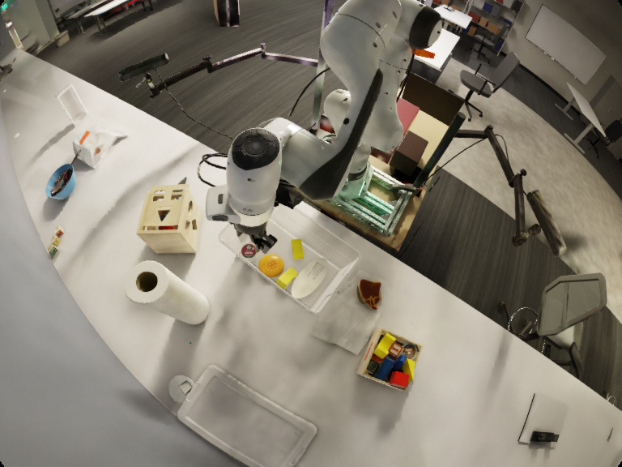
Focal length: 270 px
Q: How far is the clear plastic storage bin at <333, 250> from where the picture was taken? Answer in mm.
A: about 730 millimetres
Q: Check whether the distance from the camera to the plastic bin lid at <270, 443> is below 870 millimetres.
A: yes
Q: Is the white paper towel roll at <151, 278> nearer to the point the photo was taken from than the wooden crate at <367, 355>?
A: yes
